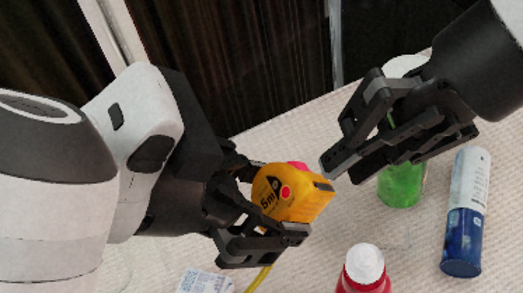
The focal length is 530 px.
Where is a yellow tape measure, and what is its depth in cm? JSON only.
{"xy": [293, 181], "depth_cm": 45.9}
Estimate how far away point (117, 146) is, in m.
0.328
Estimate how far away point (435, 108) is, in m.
0.366
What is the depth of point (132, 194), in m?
0.340
